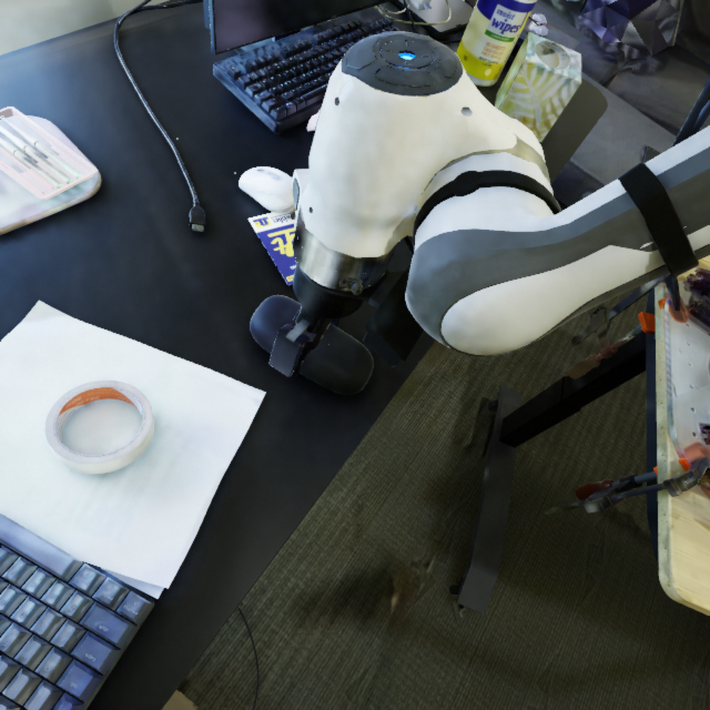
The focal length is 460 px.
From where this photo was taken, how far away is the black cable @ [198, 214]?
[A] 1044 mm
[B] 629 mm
[B] 629 mm

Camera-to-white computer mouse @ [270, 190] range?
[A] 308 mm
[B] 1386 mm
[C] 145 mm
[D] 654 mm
[D] 654 mm

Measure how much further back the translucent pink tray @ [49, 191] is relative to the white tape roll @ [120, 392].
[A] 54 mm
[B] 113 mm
[B] 113 mm

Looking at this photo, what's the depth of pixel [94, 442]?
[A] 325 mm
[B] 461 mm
[B] 461 mm

